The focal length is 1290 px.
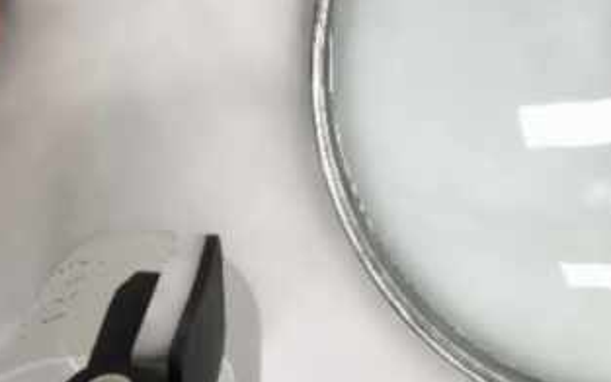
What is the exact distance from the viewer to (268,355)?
0.412 m

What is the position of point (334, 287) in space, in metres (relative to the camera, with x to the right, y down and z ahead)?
(0.009, 0.030, 0.400)

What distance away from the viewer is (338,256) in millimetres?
396

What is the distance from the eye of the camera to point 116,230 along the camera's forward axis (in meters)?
0.396

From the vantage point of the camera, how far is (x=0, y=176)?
0.390 metres

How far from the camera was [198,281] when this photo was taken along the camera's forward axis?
0.180 metres

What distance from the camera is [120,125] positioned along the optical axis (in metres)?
0.381

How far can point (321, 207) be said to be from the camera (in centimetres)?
38.9

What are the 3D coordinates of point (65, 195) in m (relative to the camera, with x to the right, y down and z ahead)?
(-0.072, 0.001, 0.392)

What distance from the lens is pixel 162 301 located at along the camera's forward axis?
6.89 inches

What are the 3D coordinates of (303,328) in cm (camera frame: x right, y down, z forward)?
(0.0, 4.3, 40.7)

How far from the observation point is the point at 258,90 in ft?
1.228
